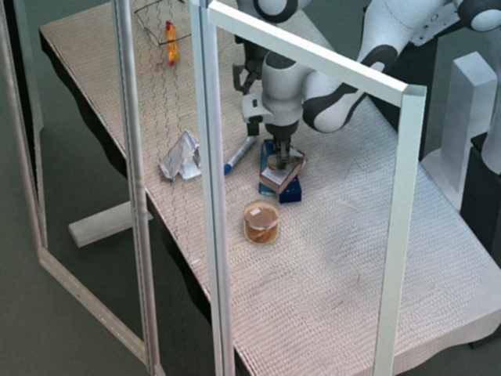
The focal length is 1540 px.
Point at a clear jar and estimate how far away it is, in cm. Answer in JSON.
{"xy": [257, 239], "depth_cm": 342.2}
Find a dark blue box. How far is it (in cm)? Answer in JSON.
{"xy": [286, 195], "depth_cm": 348.0}
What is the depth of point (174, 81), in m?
3.761
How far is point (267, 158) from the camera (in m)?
3.487
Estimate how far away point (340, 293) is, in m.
3.352
